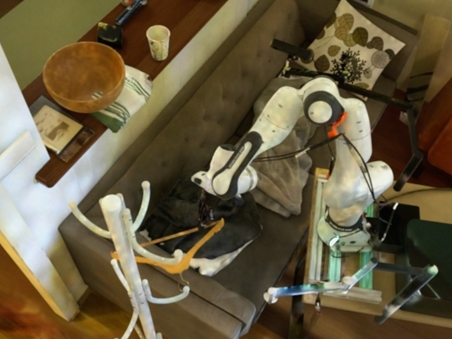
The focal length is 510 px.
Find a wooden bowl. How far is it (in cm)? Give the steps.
Pixel: (72, 83)
Edge pixels: (42, 77), (125, 77)
Span in the image = 125 − 42 = 83 px
Actual span ≈ 28.0 cm
Distance from the camera = focal length × actual span ÷ span in the image = 510 × 28.0 ÷ 83 = 172.0 cm
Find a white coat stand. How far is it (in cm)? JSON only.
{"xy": [122, 241], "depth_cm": 117.3}
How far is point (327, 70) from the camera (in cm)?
278.9
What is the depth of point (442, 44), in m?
2.913
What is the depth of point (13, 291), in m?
2.539
